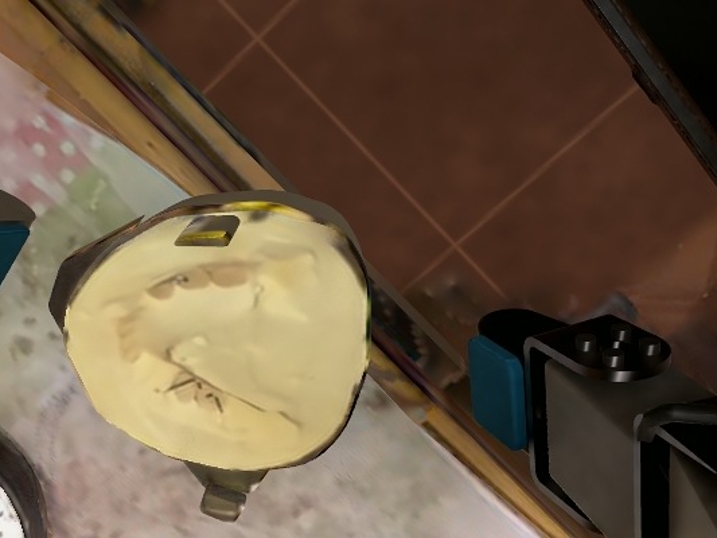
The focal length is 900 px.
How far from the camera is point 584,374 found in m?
0.165

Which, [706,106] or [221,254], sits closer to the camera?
[221,254]

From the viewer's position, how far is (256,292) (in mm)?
279

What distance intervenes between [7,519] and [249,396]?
0.103 metres

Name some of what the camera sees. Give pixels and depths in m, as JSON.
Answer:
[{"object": "yellow plaster dental mold", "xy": [267, 303], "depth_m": 0.279}]

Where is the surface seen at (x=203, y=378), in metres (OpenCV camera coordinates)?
(-0.050, 0.035, 0.291)

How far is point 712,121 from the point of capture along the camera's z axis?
0.664 m

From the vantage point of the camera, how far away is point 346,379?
0.931 feet

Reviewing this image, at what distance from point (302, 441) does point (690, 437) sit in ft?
0.580

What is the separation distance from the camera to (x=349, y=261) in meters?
0.273

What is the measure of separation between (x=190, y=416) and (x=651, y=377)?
0.571 ft

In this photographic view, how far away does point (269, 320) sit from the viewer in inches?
11.01

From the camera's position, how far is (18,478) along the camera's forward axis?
319 mm

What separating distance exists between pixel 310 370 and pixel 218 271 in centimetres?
4.2

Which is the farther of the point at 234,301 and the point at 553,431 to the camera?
the point at 234,301

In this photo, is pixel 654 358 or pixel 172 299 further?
pixel 172 299

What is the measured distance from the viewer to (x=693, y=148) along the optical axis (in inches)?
30.95

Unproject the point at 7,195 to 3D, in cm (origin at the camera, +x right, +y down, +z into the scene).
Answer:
(-7.9, -1.6, 20.2)
